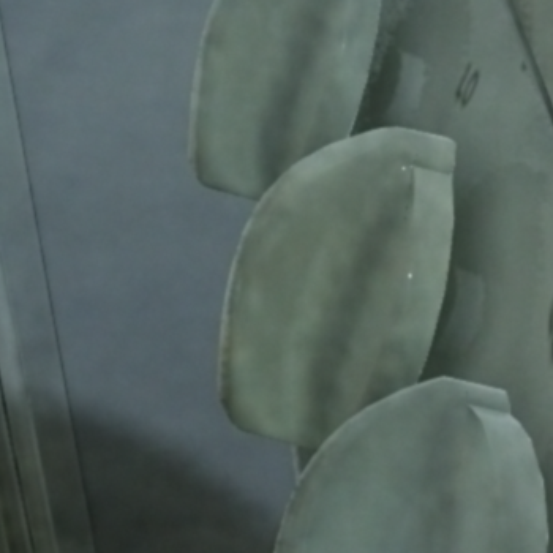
[INFO] the surface at column 452, row 144 vs the surface at column 122, row 229 farther: the surface at column 122, row 229
[INFO] the surface at column 204, row 365 depth estimate: 0.737 metres
[INFO] point-to-point distance the surface at column 386, row 441–the surface at column 13, row 95: 0.433 metres
[INFO] farther one between the surface at column 386, row 441 and the surface at column 13, row 95: the surface at column 13, row 95
[INFO] the surface at column 245, row 294 depth: 0.309 metres
[INFO] the surface at column 452, row 144 to the surface at column 122, row 229 straight line: 0.406 metres
[INFO] camera depth of the surface at column 470, row 275: 0.307 metres
